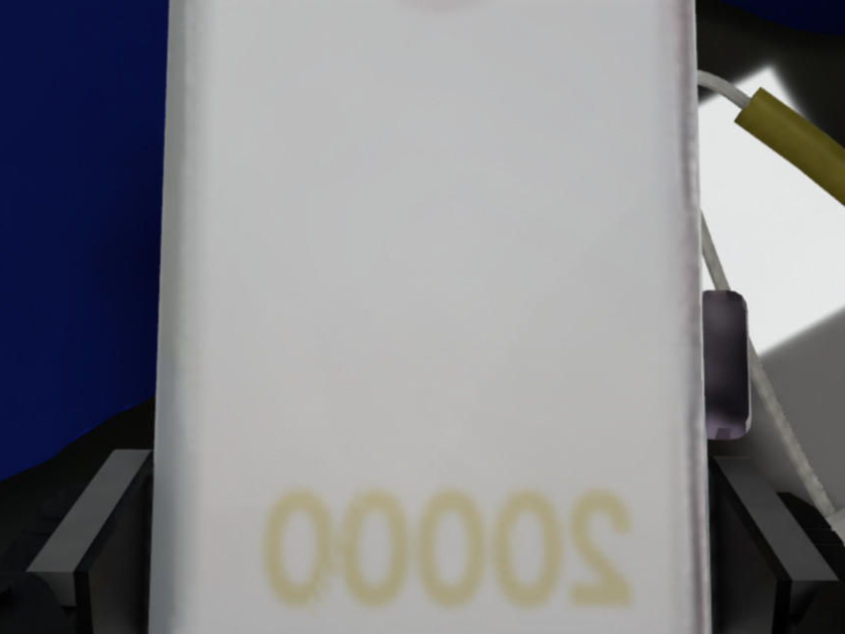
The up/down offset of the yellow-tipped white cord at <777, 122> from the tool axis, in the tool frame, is 4 centimeters up.
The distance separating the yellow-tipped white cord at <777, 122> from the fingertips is 19 centimeters.
